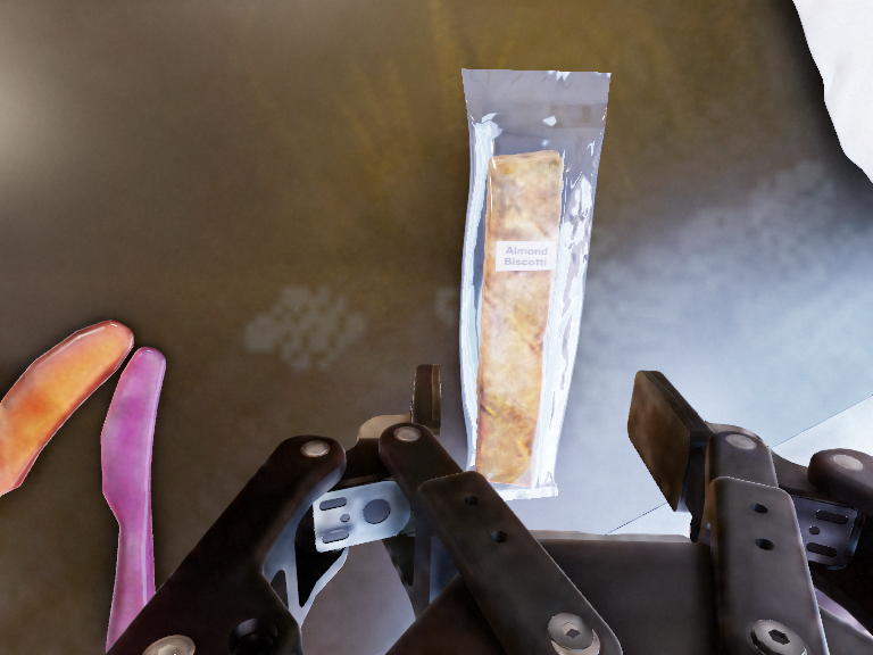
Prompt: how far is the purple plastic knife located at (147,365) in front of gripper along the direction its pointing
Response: 0.054 m

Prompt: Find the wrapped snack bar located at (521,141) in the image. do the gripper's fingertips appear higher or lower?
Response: Lower

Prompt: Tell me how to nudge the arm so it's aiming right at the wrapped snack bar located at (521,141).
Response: Left by 0.002 m, up by 0.068 m

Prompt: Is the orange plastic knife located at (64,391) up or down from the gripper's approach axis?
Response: Down

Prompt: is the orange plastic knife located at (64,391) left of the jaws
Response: Yes

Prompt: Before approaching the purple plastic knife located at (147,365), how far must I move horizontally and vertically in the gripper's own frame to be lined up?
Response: Left by 0.144 m, down by 0.017 m

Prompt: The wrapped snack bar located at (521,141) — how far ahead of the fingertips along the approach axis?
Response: 0.041 m

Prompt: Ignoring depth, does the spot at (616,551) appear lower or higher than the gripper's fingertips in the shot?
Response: Lower

